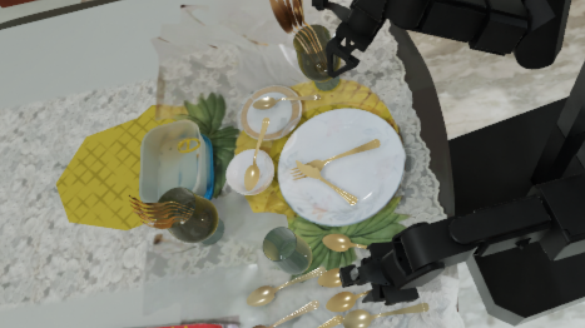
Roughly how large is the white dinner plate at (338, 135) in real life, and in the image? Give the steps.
Physical span ≈ 26.4 cm
Edge pixels: (278, 167), (405, 167)
Span in the image = 405 - 278 = 127 px
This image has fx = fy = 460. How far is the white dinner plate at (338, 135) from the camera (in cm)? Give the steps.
Distance from the camera = focal length * physical span / span in the image = 460 * 26.4 / 127 = 95.6 cm
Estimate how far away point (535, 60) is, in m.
0.875
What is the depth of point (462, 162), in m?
1.508
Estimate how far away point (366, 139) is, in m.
0.963
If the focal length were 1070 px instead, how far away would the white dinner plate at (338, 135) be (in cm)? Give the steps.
Distance from the camera = focal length * physical span / span in the image = 1070 * 26.4 / 127 = 222.4 cm
